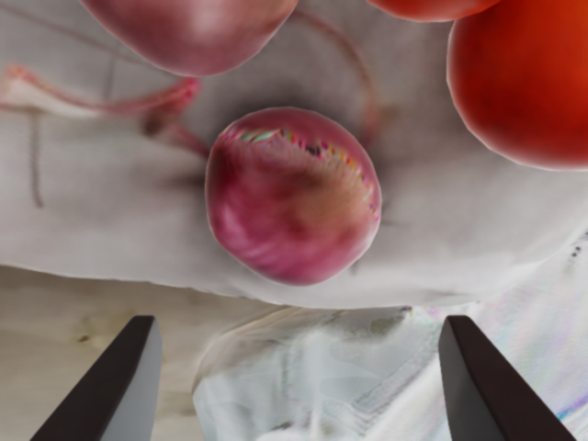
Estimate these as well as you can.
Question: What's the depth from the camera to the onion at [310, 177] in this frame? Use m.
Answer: 0.115

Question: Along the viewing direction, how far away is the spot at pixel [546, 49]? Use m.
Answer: 0.083

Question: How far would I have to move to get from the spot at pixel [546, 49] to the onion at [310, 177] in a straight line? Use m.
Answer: 0.051

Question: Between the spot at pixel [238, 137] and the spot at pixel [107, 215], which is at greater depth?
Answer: spot at pixel [107, 215]

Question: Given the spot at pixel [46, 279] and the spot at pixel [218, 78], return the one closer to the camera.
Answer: spot at pixel [218, 78]

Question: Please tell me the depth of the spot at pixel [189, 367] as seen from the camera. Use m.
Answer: 0.267

